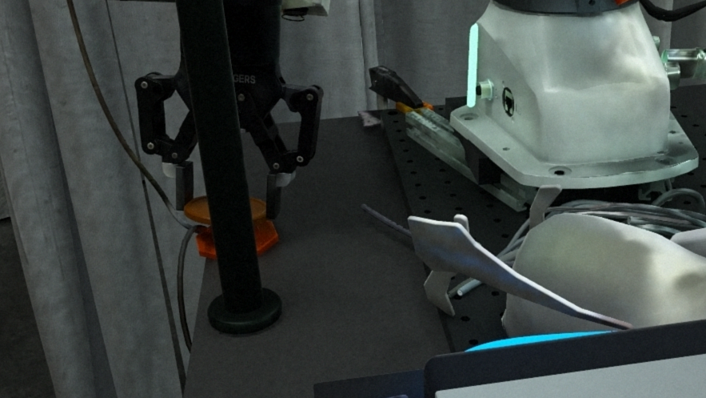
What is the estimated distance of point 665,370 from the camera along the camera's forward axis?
27.9cm

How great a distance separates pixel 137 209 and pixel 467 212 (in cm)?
64.4

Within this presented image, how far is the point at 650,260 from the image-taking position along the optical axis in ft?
1.369

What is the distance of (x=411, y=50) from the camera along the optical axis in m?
1.399

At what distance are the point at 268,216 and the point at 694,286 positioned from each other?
1.122ft

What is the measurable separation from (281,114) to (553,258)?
963 mm

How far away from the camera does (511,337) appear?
19.79 inches

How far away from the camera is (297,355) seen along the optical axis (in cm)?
53.6

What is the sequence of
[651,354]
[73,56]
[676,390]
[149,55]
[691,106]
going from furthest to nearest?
[149,55] → [73,56] → [691,106] → [651,354] → [676,390]

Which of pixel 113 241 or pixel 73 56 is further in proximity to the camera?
pixel 113 241

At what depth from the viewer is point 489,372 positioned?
0.290m

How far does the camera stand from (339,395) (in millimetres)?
351

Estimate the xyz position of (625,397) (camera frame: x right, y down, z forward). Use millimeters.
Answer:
(88, 64, 268)

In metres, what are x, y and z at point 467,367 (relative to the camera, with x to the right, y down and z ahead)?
(0.040, 0.059, 0.294)

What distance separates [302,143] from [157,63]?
21.31 inches

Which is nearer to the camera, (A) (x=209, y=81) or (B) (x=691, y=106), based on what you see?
(A) (x=209, y=81)

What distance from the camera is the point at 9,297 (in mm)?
2235
